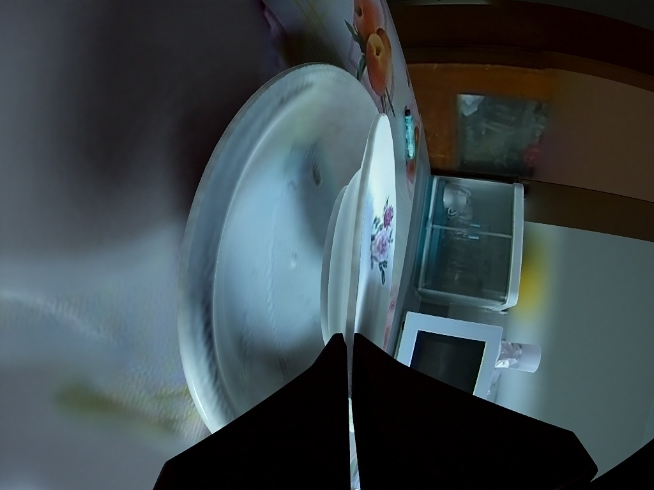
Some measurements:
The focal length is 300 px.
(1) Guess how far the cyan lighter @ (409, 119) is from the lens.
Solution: Approximately 384 millimetres.
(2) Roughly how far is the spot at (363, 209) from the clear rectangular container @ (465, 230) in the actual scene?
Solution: Approximately 726 millimetres.
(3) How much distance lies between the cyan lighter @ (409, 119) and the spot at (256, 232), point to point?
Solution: Approximately 340 millimetres.
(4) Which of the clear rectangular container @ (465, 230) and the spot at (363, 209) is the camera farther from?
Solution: The clear rectangular container @ (465, 230).
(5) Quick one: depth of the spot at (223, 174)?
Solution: Approximately 70 millimetres.
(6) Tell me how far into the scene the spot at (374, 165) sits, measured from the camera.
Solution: Approximately 152 millimetres.
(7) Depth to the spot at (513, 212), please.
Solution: Approximately 676 millimetres.
